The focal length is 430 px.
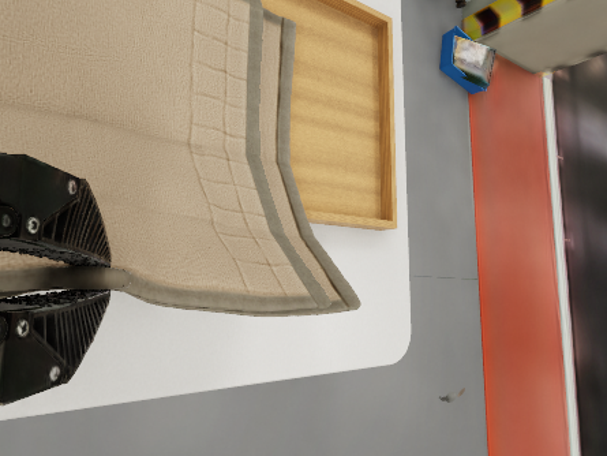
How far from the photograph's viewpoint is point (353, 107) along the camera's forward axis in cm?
50.6

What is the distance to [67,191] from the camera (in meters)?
0.14

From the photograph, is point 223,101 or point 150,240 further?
point 223,101

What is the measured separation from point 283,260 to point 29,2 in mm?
262

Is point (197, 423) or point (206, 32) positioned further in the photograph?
point (197, 423)

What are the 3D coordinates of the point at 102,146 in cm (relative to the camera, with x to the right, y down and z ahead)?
(-14.4, -5.8, 29.7)

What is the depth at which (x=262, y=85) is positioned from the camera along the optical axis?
0.42 meters

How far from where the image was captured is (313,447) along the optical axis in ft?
4.60

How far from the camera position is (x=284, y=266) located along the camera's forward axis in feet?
1.07

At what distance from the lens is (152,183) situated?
302 mm

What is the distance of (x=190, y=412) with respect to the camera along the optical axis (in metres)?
1.16

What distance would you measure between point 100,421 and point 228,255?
0.96 metres

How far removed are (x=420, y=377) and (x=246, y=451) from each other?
2.695 feet

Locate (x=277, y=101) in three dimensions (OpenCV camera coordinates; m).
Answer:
(-0.027, -0.128, 0.434)

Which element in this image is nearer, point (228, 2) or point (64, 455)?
point (228, 2)

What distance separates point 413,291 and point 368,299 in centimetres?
135.9

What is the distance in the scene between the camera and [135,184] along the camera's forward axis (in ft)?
0.95
